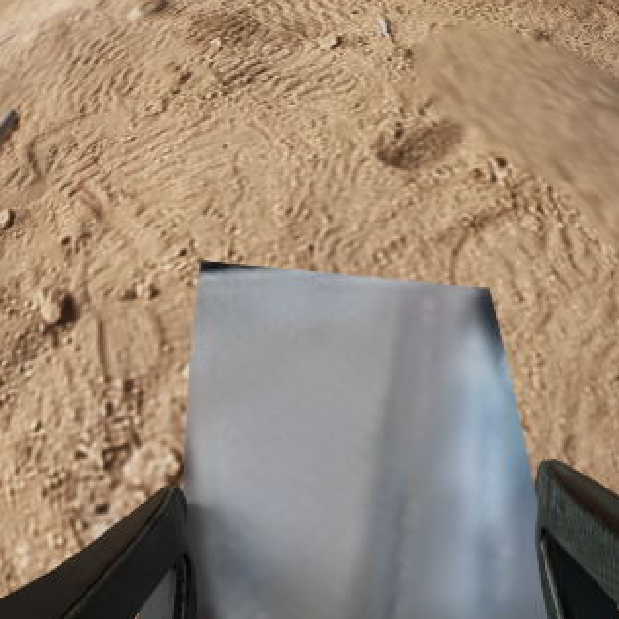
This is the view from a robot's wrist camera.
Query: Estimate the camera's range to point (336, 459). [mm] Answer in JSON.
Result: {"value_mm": 103}
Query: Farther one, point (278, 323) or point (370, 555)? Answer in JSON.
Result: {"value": "point (278, 323)"}
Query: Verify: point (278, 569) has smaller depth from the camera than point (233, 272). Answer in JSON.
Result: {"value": true}
